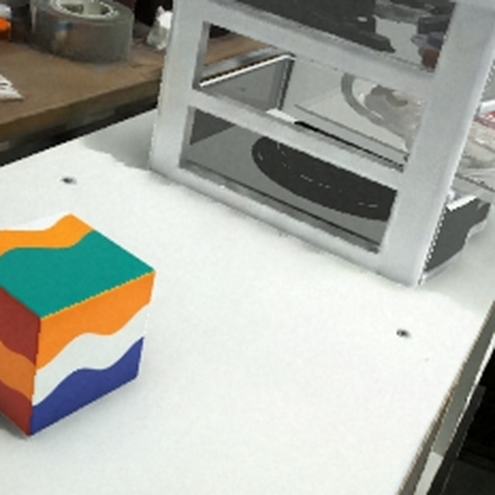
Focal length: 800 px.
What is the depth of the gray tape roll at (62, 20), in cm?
87.9
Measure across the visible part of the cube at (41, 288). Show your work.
Physical size ~ 7.8 cm
Edge pixels: (22, 224), (78, 409)
Size in pixels = sqrt((78 - 22)**2 + (409 - 224)**2) = 193 px
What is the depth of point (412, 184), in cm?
44.6
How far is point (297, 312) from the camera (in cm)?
42.2
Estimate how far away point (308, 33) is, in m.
0.448
